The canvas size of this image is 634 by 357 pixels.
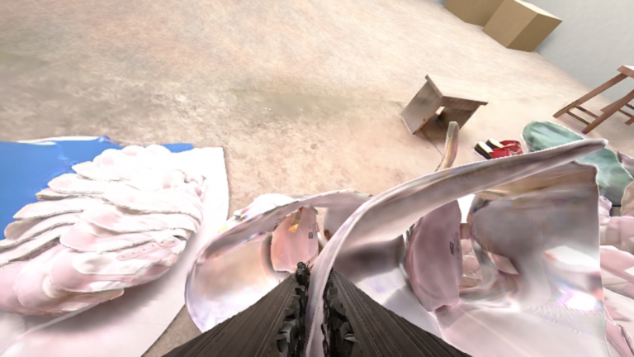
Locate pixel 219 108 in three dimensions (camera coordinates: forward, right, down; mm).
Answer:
(934, -423, -302)

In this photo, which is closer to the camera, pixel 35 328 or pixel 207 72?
pixel 35 328

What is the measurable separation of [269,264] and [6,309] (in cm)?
56.4

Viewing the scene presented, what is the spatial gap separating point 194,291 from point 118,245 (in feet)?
1.40

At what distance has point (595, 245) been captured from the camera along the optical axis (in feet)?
0.54

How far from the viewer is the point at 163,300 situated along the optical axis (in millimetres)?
501

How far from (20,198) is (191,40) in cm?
105.5

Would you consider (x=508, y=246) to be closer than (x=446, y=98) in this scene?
Yes

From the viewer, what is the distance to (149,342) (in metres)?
0.46

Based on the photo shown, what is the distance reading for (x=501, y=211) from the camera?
19.8 centimetres

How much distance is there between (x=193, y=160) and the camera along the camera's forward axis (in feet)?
2.39

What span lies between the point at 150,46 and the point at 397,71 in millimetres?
1549

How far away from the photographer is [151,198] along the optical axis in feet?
1.61

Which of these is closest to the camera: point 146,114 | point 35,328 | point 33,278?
point 33,278

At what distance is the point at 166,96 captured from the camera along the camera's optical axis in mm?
904

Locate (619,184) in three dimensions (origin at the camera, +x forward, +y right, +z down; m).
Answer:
(1.174, 1.645, 0.034)

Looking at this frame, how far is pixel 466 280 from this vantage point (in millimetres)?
351
